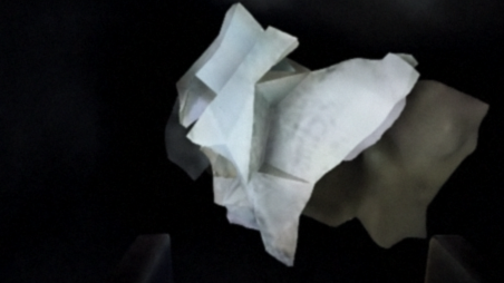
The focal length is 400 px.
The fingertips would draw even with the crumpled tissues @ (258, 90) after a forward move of 3.6 cm.
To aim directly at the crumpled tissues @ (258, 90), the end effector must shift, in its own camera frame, up.
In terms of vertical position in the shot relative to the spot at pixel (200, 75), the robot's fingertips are further down.
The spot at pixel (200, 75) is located 7.5 cm from the end effector's fingertips.
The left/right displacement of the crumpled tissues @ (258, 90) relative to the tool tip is 1.1 cm to the left.
